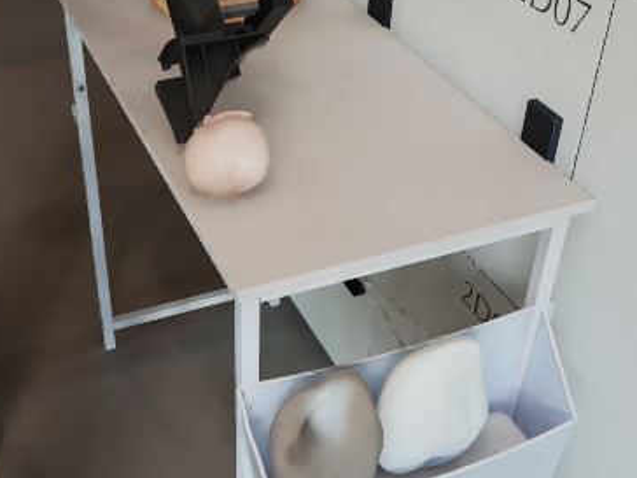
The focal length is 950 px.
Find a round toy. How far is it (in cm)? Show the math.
Location: (228, 142)
Endpoints: (183, 161), (269, 144)
Size in pixels = sqrt((269 - 183)^2 + (161 - 144)^2) = 88 px
Physical size ≈ 8.8 cm
Distance from the camera = focal length * physical size / size in pixels = 950 * 8.8 / 88 = 95.0 cm
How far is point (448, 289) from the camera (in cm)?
134.0
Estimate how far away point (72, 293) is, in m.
2.043
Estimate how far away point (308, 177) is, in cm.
102.2
